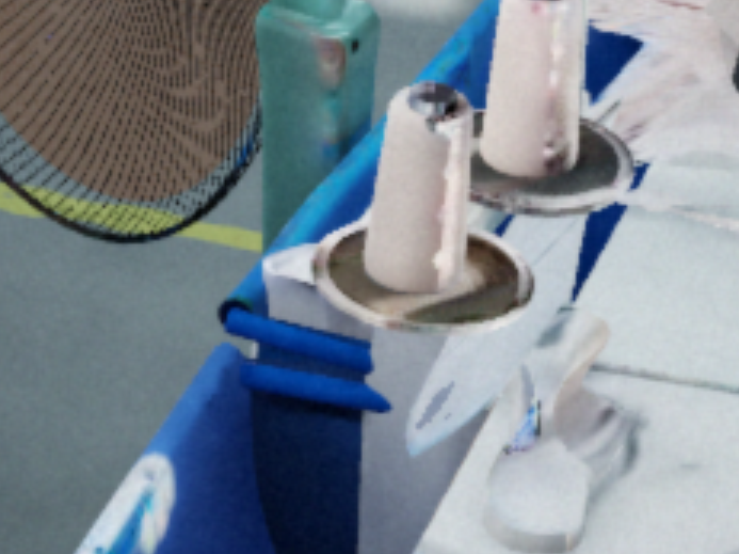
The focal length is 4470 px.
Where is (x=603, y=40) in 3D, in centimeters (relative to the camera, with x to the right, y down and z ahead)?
(17.4, -17.6, 332.5)

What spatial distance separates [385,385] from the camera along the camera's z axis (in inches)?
104.57

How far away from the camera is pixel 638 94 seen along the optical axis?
288.7 cm

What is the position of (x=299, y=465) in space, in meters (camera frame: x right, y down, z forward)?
(-0.043, 0.114, 2.713)

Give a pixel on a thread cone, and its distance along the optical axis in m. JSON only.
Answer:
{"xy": [423, 145], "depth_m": 2.217}

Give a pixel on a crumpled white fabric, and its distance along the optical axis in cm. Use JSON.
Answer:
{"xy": [571, 421], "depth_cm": 254.3}

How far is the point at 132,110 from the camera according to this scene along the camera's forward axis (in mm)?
2790

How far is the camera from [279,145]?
2.903m

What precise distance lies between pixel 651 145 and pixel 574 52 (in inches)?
20.67

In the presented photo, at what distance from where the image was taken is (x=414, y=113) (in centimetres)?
221.8

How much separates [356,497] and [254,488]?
0.064m

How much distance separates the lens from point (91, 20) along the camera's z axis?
9.020 feet

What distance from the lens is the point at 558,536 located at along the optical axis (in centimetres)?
243.4

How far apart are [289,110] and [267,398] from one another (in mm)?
262

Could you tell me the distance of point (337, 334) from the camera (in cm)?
266.5
